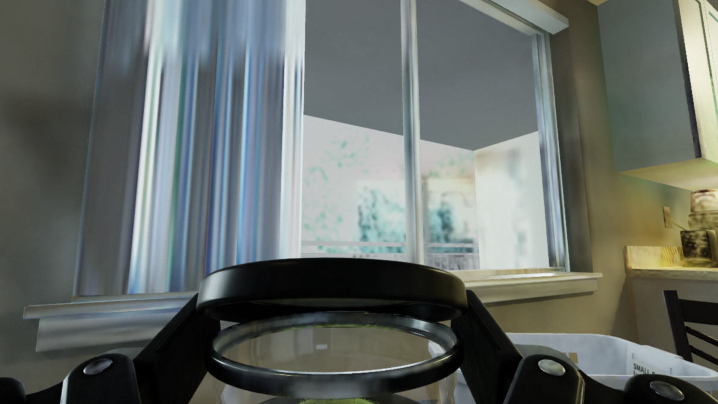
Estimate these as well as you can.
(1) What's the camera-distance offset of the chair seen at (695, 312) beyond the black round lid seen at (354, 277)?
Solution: roughly 76.8 centimeters
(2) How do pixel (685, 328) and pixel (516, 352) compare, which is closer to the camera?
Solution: pixel (516, 352)
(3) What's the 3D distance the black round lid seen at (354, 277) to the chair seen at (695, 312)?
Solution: roughly 113.3 centimeters
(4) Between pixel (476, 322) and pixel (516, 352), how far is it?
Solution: roughly 1.4 centimeters
